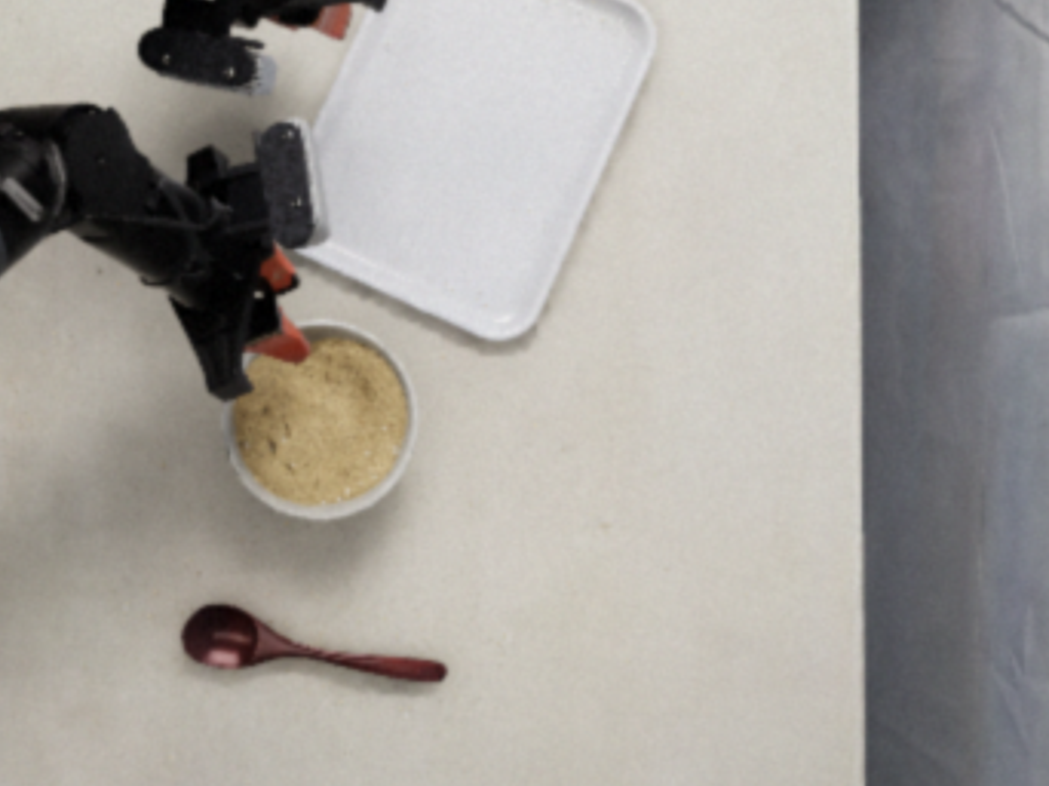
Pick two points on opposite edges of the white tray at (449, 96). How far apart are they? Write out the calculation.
Real size ≈ 19.3 cm
Edge pixels: (340, 68), (594, 184)
Size in pixels = √((594 − 340)² + (184 − 68)²) = 279 px
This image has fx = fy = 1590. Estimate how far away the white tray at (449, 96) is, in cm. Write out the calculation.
Distance from the camera = focal length × real size ÷ size in pixels = 1590 × 19.3 ÷ 279 = 110.0 cm
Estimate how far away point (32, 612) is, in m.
1.052
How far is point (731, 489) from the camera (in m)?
1.096
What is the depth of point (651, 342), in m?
1.102
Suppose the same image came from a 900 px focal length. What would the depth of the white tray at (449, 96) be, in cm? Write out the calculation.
Distance from the camera = focal length × real size ÷ size in pixels = 900 × 19.3 ÷ 279 = 62.3 cm
